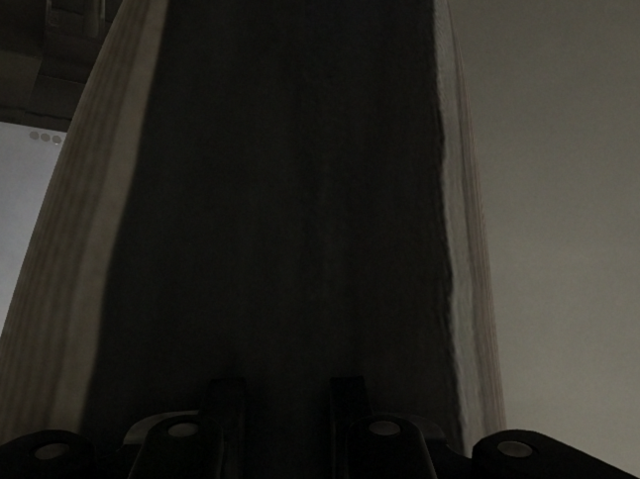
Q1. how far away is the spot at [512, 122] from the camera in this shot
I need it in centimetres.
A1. about 191.4 cm

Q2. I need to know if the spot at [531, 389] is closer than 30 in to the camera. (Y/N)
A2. N

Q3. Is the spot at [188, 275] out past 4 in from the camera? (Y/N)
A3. Y

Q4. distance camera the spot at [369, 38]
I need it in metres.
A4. about 0.174 m

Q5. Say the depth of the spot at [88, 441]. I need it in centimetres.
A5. about 9.0 cm

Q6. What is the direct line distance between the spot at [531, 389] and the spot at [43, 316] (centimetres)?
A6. about 182.2 cm

